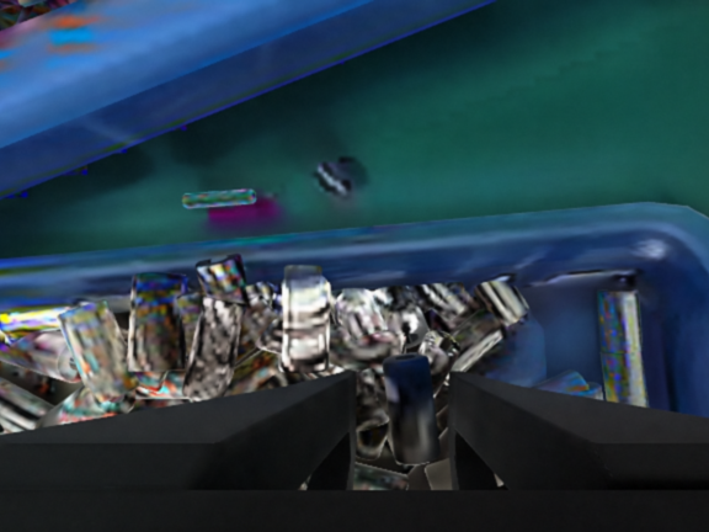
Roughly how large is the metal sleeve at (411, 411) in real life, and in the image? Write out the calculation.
Physical size ≈ 2.1 cm
Edge pixels: (404, 353), (418, 464)
Size in pixels = √((418 − 404)² + (464 − 353)²) = 112 px
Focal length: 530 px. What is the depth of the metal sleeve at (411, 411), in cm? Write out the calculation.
Depth = focal length × physical size / size in pixels = 530 × 2.1 / 112 = 9.9 cm
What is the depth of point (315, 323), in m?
0.11
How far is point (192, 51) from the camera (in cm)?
7.5
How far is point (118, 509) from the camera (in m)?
0.03
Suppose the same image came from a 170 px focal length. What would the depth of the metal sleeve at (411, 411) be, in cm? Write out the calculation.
Depth = focal length × physical size / size in pixels = 170 × 2.1 / 112 = 3.2 cm
